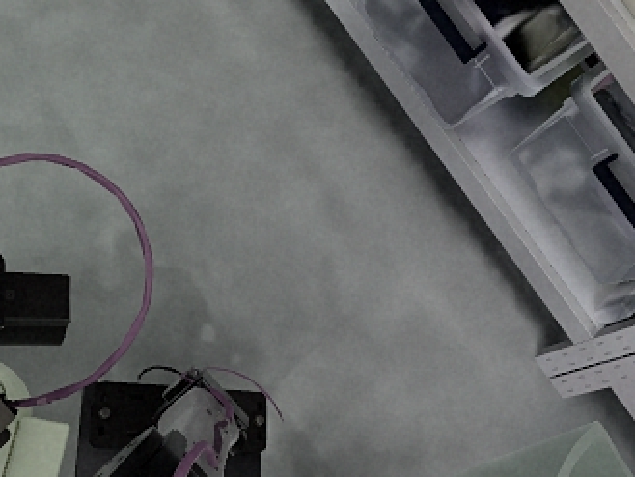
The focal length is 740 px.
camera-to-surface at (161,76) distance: 1.5 m.
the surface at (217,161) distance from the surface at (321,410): 0.5 m.
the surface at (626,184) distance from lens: 1.3 m.
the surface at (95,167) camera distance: 1.3 m.
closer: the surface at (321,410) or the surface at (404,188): The surface at (321,410).
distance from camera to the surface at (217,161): 1.5 m.
